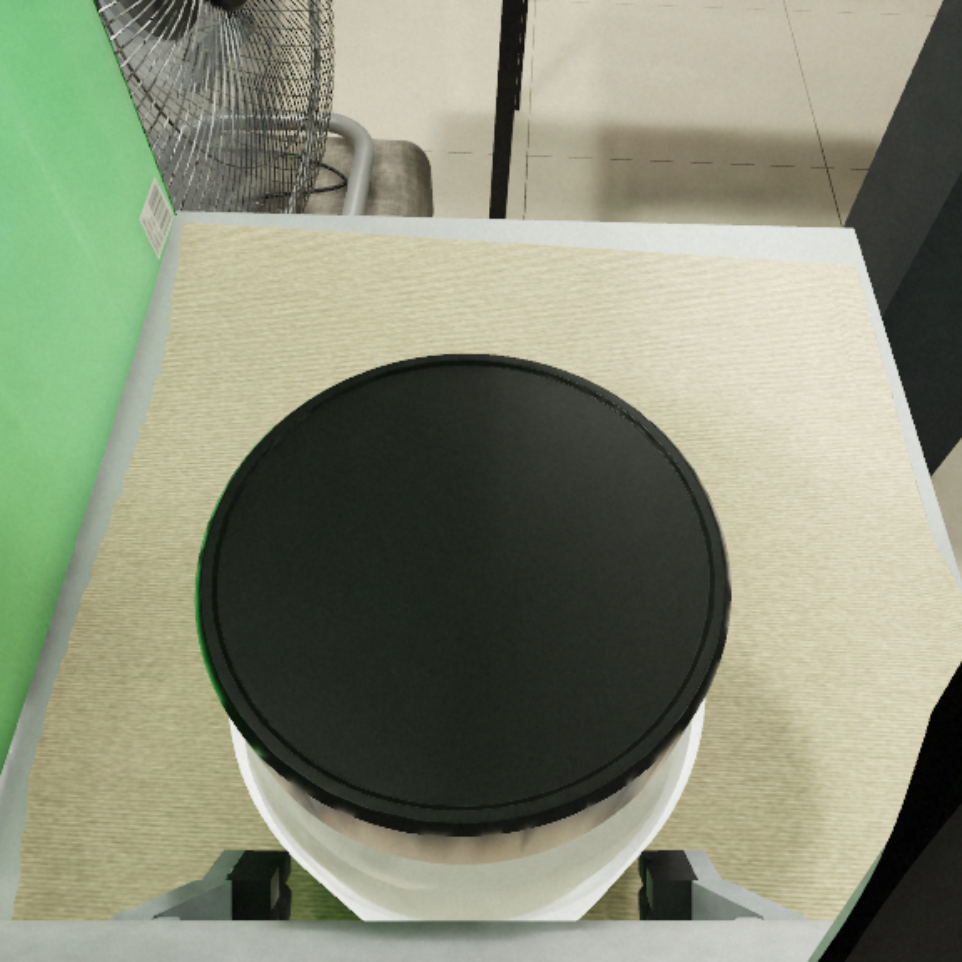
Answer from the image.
Q: left or right to line up w/ the spot at (670, 363)?
A: right
Q: need to line the fingers up with the spot at (40, 902), which way, left or right?
A: left
Q: Does the TCP fall short of the spot at (40, 902) after 10 centimeters along its heading?
A: No
Q: The spot at (670, 363): how far in front of the fingers, along the direction the hand points, in cm? Leave out the unit.
A: 20.8
